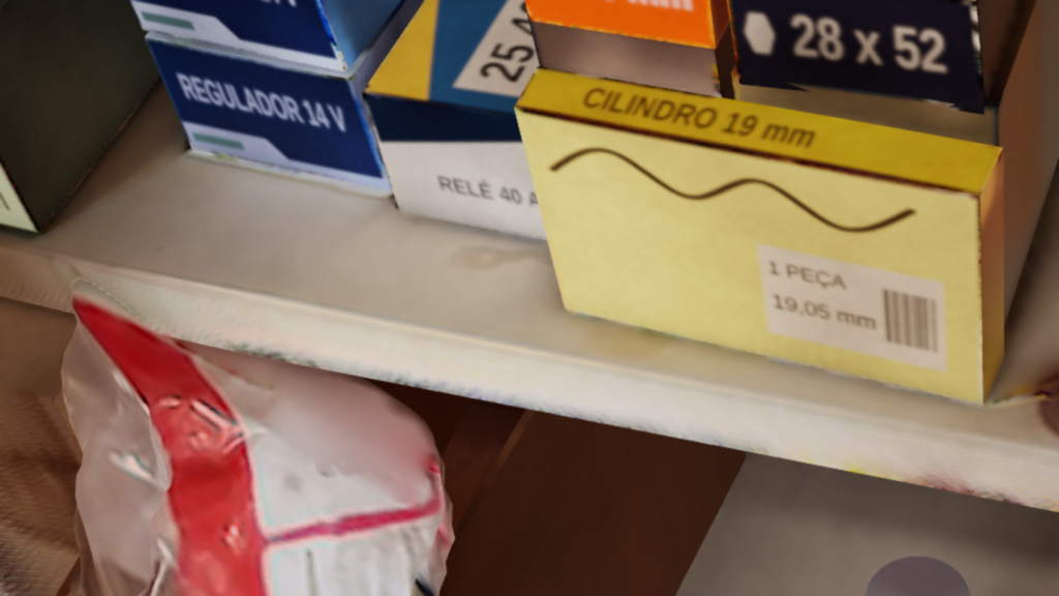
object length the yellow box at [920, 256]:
0.14 meters.
